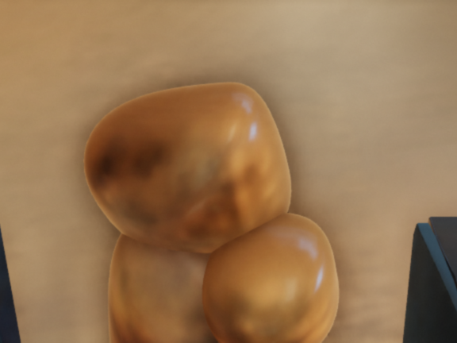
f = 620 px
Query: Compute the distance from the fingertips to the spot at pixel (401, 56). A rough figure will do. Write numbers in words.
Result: six centimetres
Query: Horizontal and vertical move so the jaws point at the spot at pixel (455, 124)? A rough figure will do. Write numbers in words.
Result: right: four centimetres, up: one centimetre
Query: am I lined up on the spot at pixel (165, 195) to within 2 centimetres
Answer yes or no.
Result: yes
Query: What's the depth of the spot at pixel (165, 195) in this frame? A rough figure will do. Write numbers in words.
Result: nine centimetres
